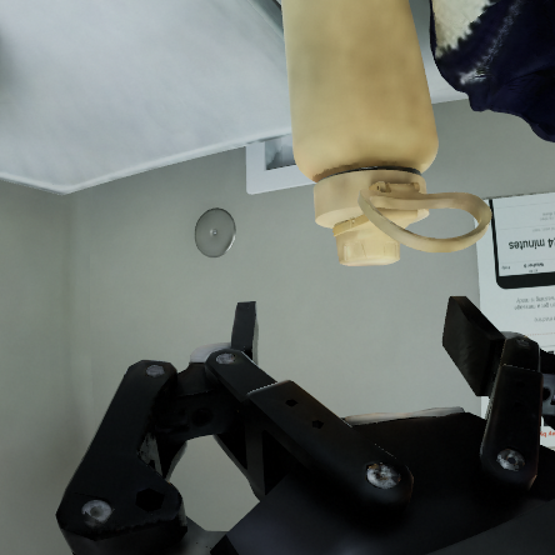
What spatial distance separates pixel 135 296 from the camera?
1.033m

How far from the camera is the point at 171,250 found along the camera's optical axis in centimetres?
98.6

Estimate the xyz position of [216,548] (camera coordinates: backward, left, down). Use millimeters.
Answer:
(-68, 10, 47)

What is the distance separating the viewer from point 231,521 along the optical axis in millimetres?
874

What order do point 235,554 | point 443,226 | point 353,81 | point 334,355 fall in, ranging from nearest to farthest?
point 235,554, point 353,81, point 443,226, point 334,355

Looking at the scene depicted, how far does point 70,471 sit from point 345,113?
111.8 cm

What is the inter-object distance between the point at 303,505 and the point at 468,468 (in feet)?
0.111

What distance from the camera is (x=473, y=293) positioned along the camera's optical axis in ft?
2.243

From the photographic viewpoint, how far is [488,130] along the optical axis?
0.679 m

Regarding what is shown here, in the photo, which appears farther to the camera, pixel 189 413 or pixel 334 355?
pixel 334 355

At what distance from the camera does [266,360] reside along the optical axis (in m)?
0.856

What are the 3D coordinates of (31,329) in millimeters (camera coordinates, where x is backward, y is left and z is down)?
(-949, 577, 126)

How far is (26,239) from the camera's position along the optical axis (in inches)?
37.40

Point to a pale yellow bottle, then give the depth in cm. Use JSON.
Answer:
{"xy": [344, 81], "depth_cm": 22.8}

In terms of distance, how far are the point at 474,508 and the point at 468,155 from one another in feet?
2.398

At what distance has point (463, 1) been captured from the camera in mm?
254

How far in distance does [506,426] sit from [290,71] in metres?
0.243

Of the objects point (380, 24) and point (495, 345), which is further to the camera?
point (380, 24)
